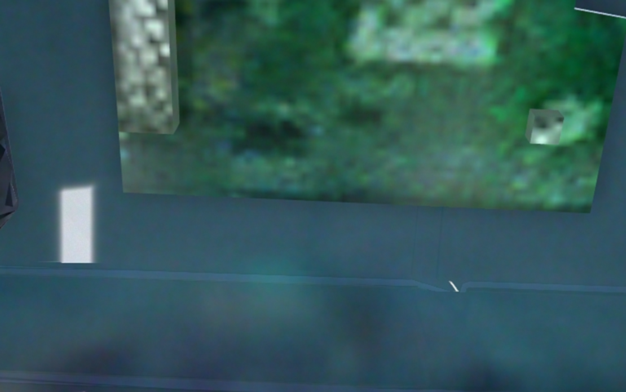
the spot at (x=307, y=178) depth (from camera): 10.9 cm
the spot at (x=249, y=106) depth estimate: 10.5 cm
the spot at (x=486, y=37) distance from lens: 10.0 cm
the spot at (x=308, y=192) distance from lens: 11.0 cm
real distance the spot at (x=307, y=178) to the spot at (x=308, y=192): 0.2 cm
